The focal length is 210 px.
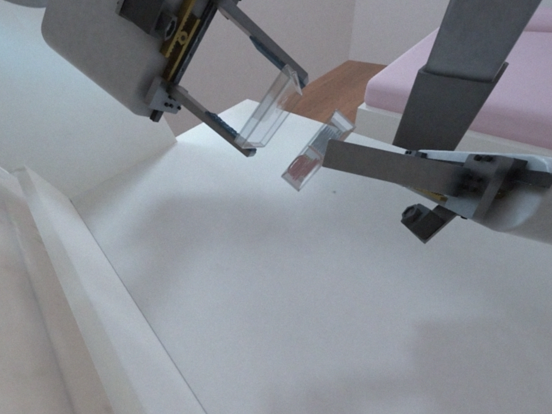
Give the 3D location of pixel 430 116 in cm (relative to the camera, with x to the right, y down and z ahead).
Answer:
(35.5, -21.0, 45.6)

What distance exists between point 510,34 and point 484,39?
0.106ft

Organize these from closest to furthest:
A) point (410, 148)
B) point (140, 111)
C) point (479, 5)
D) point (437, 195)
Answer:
point (437, 195) → point (140, 111) → point (479, 5) → point (410, 148)

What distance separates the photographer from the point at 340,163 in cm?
14.1

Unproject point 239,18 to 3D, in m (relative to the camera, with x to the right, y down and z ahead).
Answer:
(-0.027, -0.146, 0.161)

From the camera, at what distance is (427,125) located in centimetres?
47.1

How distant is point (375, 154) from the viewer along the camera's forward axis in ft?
0.442

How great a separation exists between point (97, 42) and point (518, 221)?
31.2 cm

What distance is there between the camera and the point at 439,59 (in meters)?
0.395

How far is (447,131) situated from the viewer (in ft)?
1.477

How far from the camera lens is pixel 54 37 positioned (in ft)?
0.592

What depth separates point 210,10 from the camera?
178 mm

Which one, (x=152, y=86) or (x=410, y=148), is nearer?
(x=152, y=86)

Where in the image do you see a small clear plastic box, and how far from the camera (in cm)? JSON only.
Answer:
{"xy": [314, 152], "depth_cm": 15.1}

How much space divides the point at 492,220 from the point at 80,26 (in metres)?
0.326

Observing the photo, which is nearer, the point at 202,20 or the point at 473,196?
the point at 473,196

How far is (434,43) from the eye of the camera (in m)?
0.390

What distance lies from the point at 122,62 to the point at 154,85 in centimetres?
2.8
